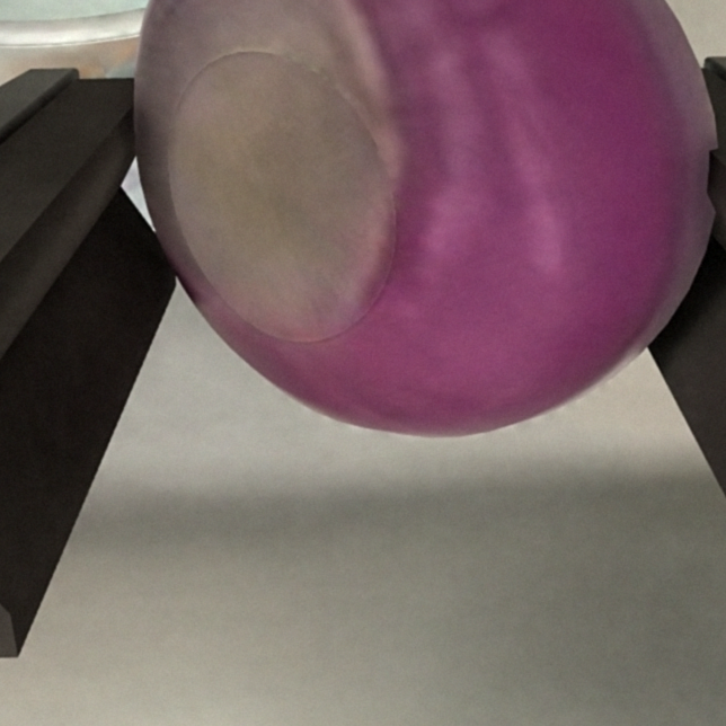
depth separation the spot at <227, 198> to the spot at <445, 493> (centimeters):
15
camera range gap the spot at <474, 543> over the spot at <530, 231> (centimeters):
16
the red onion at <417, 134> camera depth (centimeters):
8
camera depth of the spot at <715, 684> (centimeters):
22
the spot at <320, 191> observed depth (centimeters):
8
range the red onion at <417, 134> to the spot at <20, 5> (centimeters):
23
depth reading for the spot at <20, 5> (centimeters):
27
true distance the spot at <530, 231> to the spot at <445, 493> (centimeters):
16
